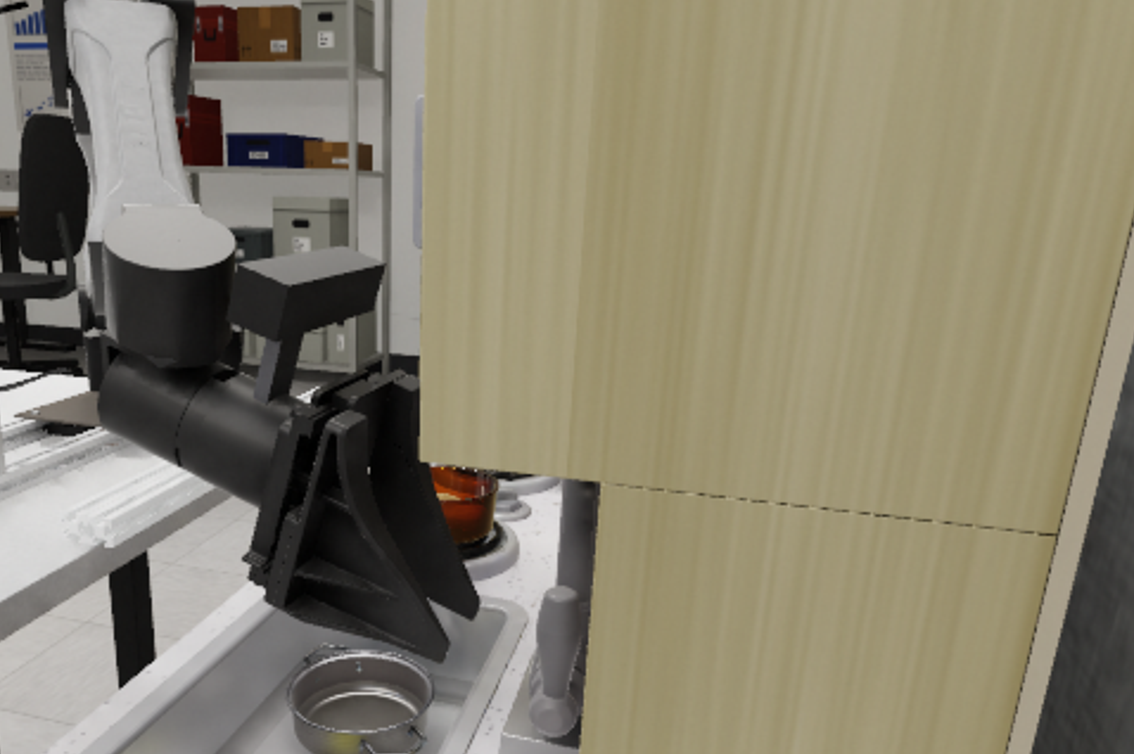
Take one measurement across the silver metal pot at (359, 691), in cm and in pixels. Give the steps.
Real span ≈ 9.3 cm
Edges: (287, 696), (426, 716)
Apparent span = sqrt((426 - 287)^2 + (716 - 696)^2) = 140 px
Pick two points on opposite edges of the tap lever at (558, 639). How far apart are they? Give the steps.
Real span ≈ 5.7 cm
Edges: (558, 585), (558, 698)
Apparent span = 698 - 585 = 113 px
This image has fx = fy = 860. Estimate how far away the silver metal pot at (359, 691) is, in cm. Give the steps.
Distance = focal length * real span / apparent span = 860 * 9.3 / 140 = 57.1 cm
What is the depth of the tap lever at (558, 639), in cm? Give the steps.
Distance = focal length * real span / apparent span = 860 * 5.7 / 113 = 43.4 cm
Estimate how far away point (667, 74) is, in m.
0.195
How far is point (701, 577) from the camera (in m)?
0.224
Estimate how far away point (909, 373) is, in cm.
19.8
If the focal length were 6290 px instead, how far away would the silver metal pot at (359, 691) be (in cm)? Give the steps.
Distance = focal length * real span / apparent span = 6290 * 9.3 / 140 = 417.8 cm
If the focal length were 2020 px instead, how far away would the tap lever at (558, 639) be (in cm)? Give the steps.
Distance = focal length * real span / apparent span = 2020 * 5.7 / 113 = 101.9 cm
